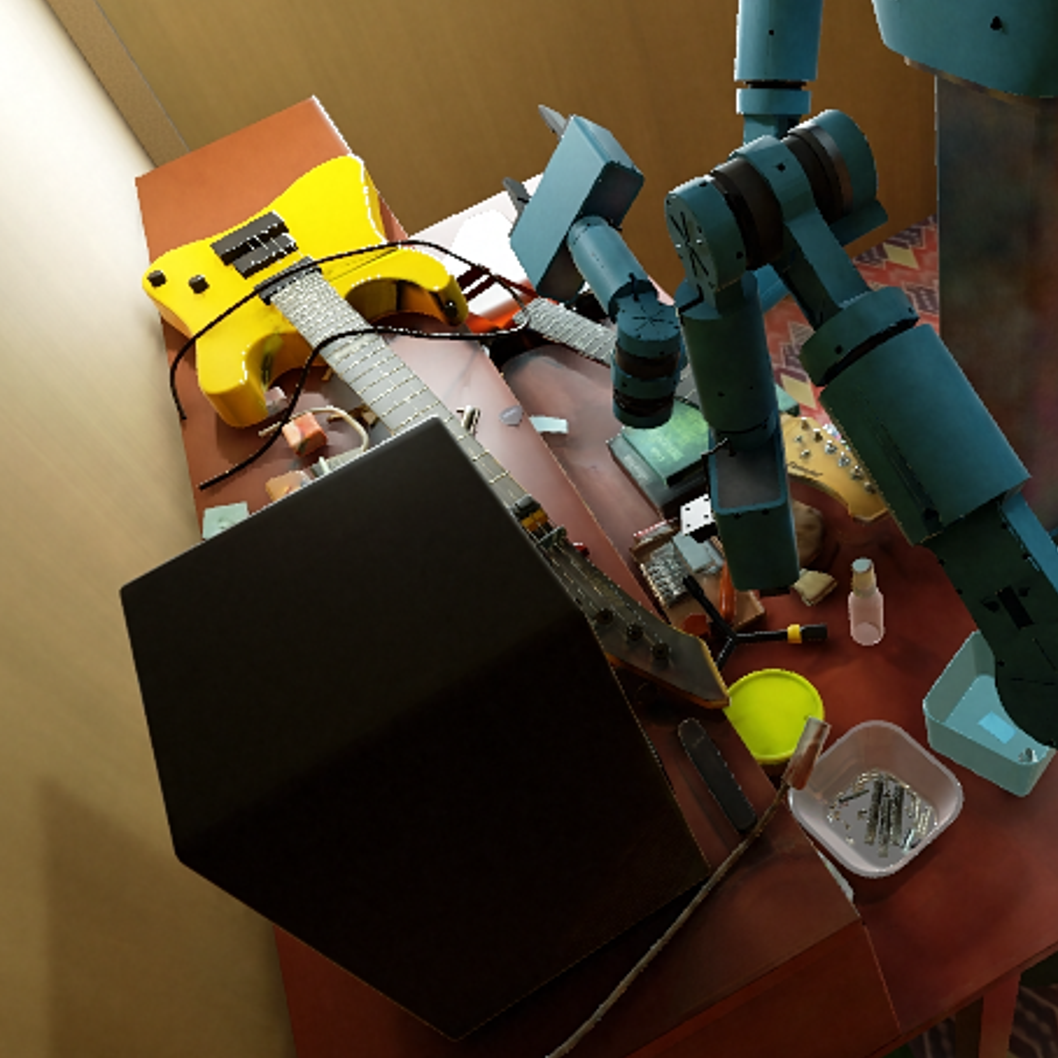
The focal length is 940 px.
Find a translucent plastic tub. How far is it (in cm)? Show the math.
Position in the image: (877, 739)
Endpoints: (827, 749), (925, 847)
Size in pixels = √((925 - 827)² + (847 - 749)²) = 139 px
True size ≈ 11.4 cm
Depth = focal length × true size / size in pixels = 940 × 11.4 / 139 = 77.1 cm
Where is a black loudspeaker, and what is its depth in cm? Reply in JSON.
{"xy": [311, 777], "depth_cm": 33.2}
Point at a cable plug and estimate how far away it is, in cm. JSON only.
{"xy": [809, 746], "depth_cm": 52.4}
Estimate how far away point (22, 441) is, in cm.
61.5
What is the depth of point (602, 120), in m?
2.161
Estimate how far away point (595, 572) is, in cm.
63.2
